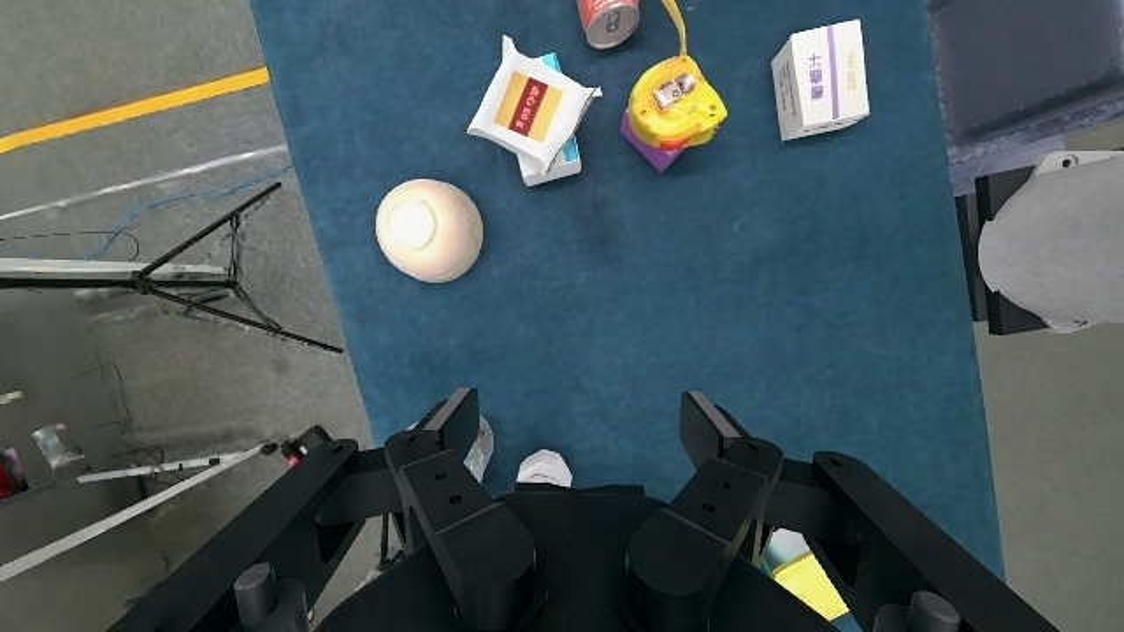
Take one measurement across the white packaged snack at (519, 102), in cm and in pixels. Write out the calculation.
Real size ≈ 9.0 cm
Edge pixels: (490, 86), (573, 132)
Size in pixels = √((573 − 490)² + (132 − 86)²) = 95 px
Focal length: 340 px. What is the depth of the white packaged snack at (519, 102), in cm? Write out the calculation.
Distance = focal length × real size / size in pixels = 340 × 9.0 / 95 = 32.2 cm
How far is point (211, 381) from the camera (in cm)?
122.4
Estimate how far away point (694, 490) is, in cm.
7.0
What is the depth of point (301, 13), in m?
0.386
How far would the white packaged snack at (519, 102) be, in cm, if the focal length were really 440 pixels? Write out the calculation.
Distance = focal length × real size / size in pixels = 440 × 9.0 / 95 = 41.7 cm
